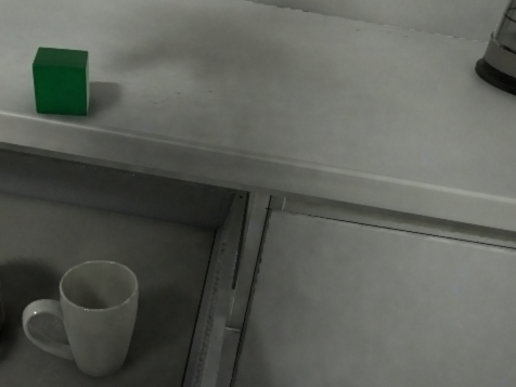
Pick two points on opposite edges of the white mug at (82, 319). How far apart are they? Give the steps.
True size ≈ 10.5 cm
Endpoints: (62, 357), (114, 262)
Apparent size = √((114 − 62)² + (357 − 262)²) = 108 px
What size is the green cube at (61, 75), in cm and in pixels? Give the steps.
True size ≈ 6.7 cm
Endpoints: (61, 48), (61, 114)
Apparent size = 114 − 48 = 66 px
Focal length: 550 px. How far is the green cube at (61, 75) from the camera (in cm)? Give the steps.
Distance from the camera = focal length × true size ÷ apparent size = 550 × 6.7 ÷ 66 = 55.8 cm
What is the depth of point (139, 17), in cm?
83.3
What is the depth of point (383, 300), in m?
0.633
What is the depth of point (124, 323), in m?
0.500
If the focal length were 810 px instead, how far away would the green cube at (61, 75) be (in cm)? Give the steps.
Distance from the camera = focal length × true size ÷ apparent size = 810 × 6.7 ÷ 66 = 82.2 cm
